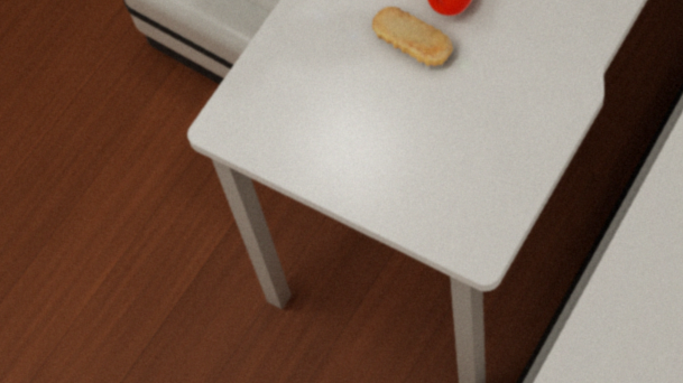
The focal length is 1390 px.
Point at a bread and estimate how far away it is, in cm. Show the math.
Position in the image: (424, 43)
Opposite edges: (375, 15), (448, 57)
Span in the image = √((448 − 375)² + (57 − 15)²) = 84 px
True span ≈ 15.2 cm
Depth = focal length × true span / span in the image = 1390 × 15.2 / 84 = 251.5 cm
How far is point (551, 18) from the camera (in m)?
2.40
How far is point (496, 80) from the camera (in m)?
2.36
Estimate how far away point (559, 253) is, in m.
3.00
